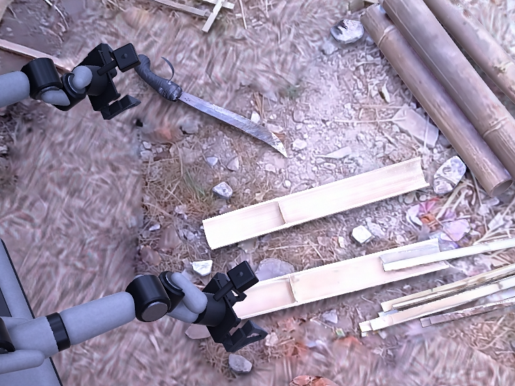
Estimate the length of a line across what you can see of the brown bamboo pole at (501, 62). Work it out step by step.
Actual span ≈ 6.6 cm
Edge pixels: (487, 75), (509, 55)
Span in pixels = √((509 - 487)² + (75 - 55)²) = 30 px
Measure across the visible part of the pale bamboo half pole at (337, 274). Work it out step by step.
Actual span ≈ 7.4 cm
Edge pixels: (334, 262), (342, 294)
Span in pixels = √((342 - 334)² + (294 - 262)²) = 33 px
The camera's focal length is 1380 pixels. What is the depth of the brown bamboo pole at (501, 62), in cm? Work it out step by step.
Distance from the camera = focal length · actual span / span in pixels = 1380 · 6.6 / 30 = 303.6 cm
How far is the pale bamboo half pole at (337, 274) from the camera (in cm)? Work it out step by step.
Distance from the camera = focal length · actual span / span in pixels = 1380 · 7.4 / 33 = 309.5 cm
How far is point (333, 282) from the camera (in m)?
2.981
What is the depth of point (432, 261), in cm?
299.9
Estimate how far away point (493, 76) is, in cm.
315.7
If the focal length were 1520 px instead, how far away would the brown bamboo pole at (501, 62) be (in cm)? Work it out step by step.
Distance from the camera = focal length · actual span / span in pixels = 1520 · 6.6 / 30 = 334.4 cm
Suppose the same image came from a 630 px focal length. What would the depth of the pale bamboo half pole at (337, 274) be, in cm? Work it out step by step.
Distance from the camera = focal length · actual span / span in pixels = 630 · 7.4 / 33 = 141.3 cm
